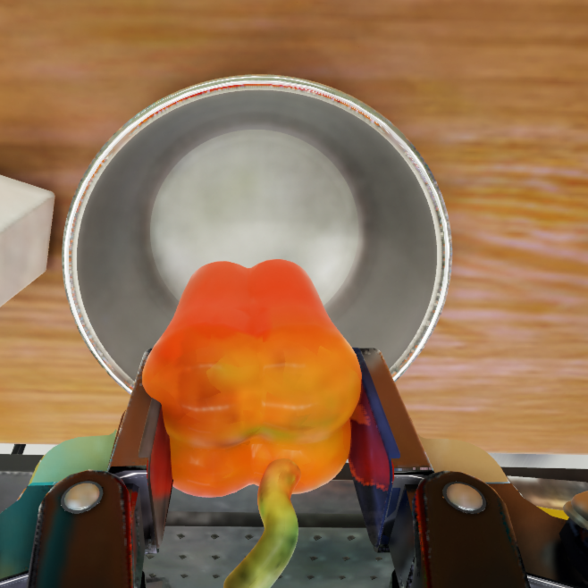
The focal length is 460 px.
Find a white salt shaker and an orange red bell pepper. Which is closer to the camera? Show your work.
White salt shaker: at (3, 231), depth ≈ 14.3 cm
Orange red bell pepper: at (264, 327), depth ≈ 8.9 cm
Compare the depths: 8.9 < 14.3
Closer: orange red bell pepper
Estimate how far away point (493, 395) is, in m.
0.227
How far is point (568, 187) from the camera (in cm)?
17.5
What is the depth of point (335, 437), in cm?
9.4
